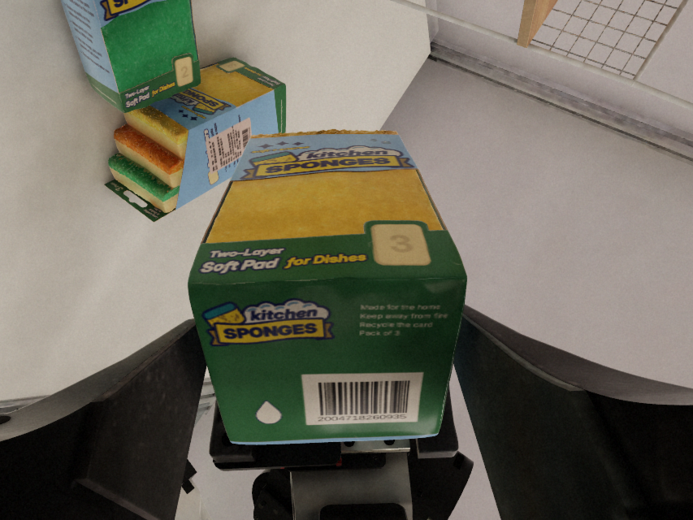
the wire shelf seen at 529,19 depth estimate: 0.269m
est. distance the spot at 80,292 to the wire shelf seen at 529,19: 0.437m
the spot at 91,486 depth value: 0.079m
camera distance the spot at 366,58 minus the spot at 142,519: 0.502m
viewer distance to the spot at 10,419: 0.073m
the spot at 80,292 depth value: 0.403m
